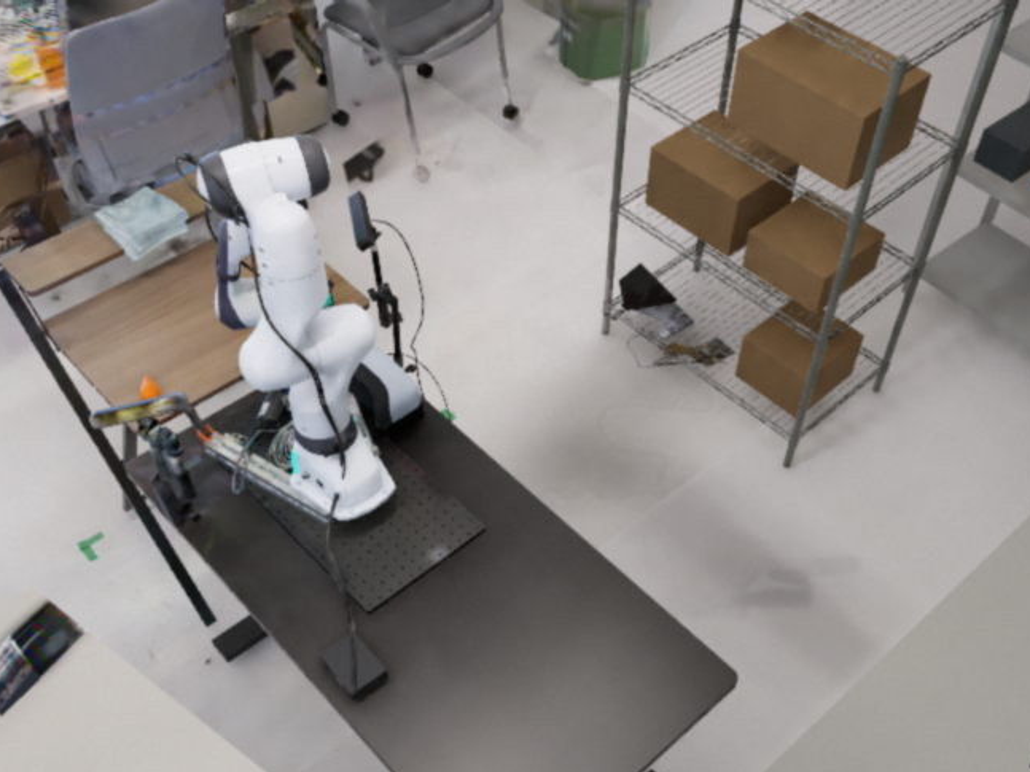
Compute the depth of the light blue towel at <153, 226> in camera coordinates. The light blue towel at <153, 226> sits about 271 cm away.
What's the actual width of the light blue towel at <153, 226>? It measures about 17 cm.
